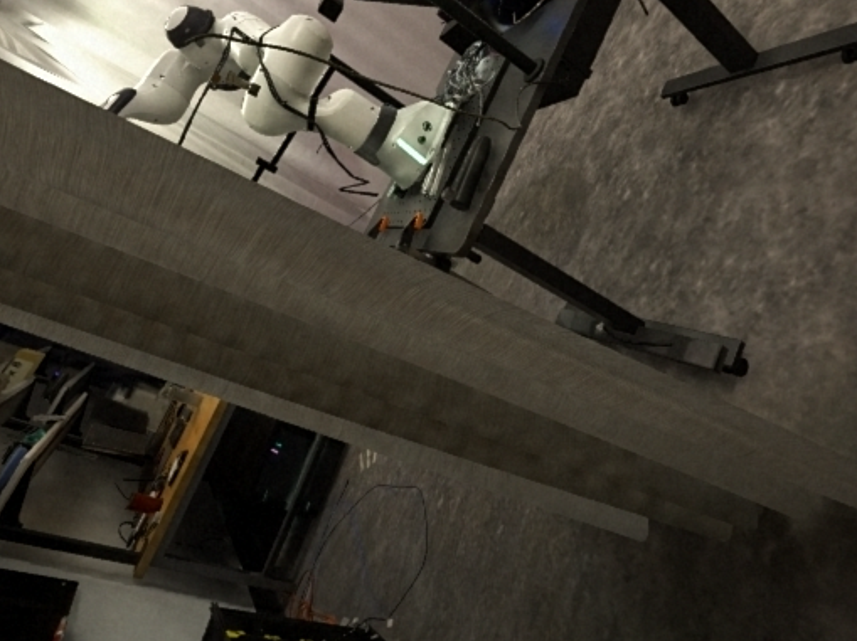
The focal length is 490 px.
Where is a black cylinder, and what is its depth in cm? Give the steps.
Pixel: (462, 192)
Edge pixels: (452, 206), (488, 136)
Span in pixels = √((488 - 452)² + (206 - 136)²) = 79 px
Actual span ≈ 15.3 cm
Depth = focal length · actual span / span in pixels = 490 · 15.3 / 79 = 94.9 cm
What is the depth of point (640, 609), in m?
1.147
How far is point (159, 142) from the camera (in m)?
0.266
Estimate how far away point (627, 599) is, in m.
1.182
